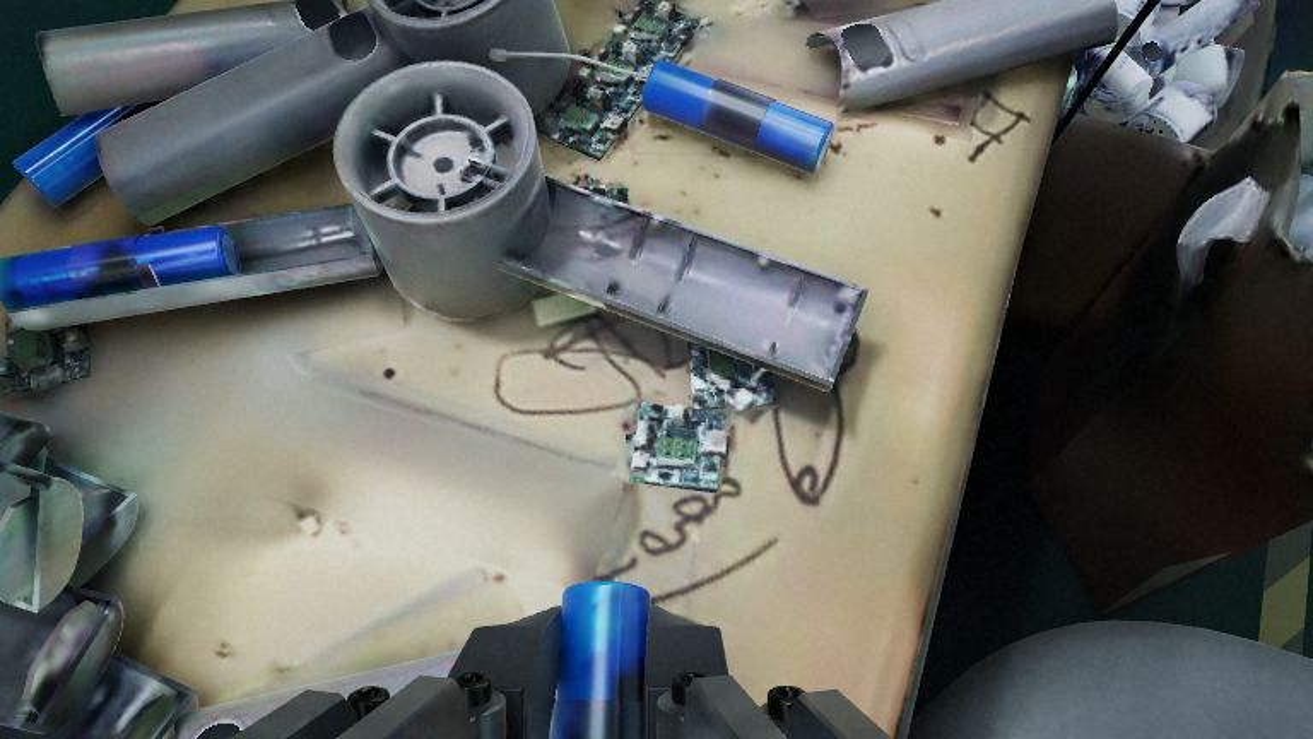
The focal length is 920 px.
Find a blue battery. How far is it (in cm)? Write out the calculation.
Position in the image: (751, 112)
Endpoints: (654, 114), (672, 63)
Apparent span = sqrt((672 - 654)**2 + (114 - 63)**2) = 54 px
Physical span ~ 1.8 cm
Distance = focal length * physical span / apparent span = 920 * 1.8 / 54 = 30.7 cm
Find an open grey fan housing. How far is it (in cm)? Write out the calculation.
Position in the image: (424, 137)
Endpoints: (338, 120), (769, 371)
Apparent span = sqrt((769 - 338)**2 + (371 - 120)**2) = 499 px
Physical span ~ 13.8 cm
Distance = focal length * physical span / apparent span = 920 * 13.8 / 499 = 25.4 cm
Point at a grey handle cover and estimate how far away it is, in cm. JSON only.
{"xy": [961, 55], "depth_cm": 31.2}
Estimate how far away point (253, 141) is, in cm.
28.6
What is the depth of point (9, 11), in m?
0.356
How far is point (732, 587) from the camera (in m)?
0.248
